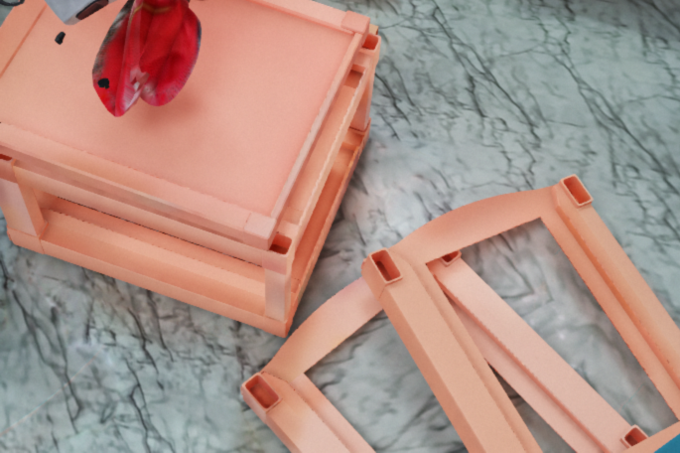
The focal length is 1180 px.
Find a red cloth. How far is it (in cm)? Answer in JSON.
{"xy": [156, 65], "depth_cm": 112.1}
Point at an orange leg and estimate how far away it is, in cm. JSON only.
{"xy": [274, 300], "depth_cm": 125.5}
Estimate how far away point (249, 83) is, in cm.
122.6
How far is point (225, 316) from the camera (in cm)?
133.4
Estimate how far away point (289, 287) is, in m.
1.25
